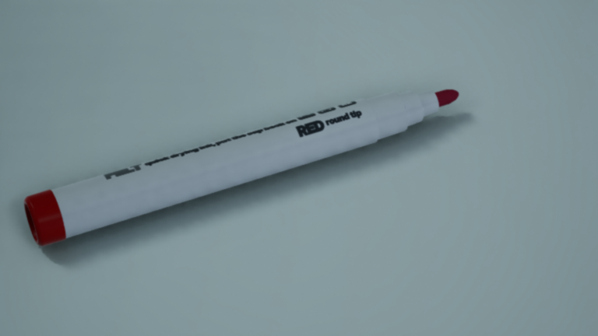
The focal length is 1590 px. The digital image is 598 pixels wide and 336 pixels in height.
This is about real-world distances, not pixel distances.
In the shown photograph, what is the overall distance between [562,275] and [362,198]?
0.056 metres

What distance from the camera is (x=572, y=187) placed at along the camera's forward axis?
1.365ft

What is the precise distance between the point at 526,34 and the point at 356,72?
0.052 m

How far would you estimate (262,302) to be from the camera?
1.277 feet

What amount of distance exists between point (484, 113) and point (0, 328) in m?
0.144

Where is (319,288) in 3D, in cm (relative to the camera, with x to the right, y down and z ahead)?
(0.5, 3.0, 39.2)

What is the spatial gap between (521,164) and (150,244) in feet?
0.330

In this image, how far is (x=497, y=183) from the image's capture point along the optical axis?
1.370 feet

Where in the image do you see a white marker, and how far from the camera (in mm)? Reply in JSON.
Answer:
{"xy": [123, 187], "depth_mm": 402}

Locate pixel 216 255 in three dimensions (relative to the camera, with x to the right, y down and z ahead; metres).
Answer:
(-0.021, 0.022, 0.401)

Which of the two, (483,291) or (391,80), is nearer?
(483,291)

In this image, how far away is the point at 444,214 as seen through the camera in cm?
41.0

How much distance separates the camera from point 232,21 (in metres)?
0.467

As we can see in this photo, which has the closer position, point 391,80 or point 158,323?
point 158,323

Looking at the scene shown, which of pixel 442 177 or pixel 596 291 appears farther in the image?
pixel 442 177

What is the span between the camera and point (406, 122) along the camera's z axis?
425 millimetres

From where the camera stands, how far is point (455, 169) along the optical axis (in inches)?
16.59

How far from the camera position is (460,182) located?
0.418m
